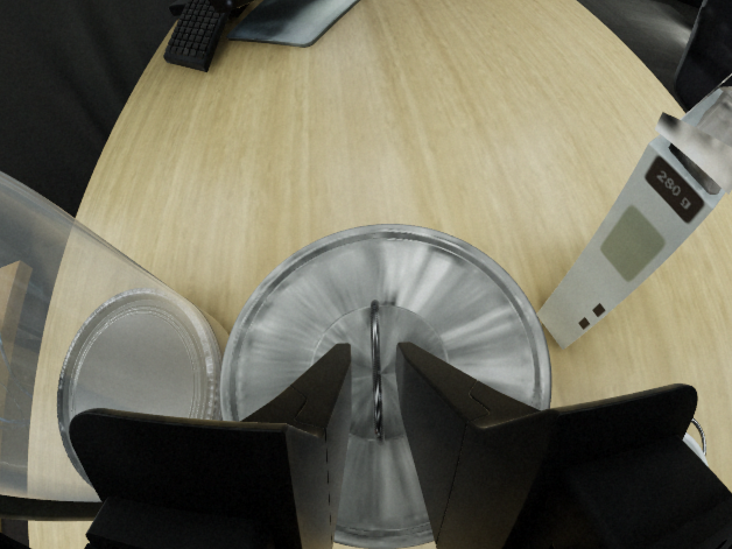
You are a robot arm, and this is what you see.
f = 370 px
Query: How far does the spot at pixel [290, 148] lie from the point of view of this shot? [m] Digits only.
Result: 0.332
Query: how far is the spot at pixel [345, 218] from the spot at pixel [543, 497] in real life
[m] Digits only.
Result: 0.261
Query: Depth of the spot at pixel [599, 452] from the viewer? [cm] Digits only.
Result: 3.6
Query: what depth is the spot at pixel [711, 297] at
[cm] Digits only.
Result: 21.2
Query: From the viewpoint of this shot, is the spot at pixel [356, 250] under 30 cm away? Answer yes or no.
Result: Yes.
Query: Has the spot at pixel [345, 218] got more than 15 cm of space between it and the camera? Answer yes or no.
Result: Yes.
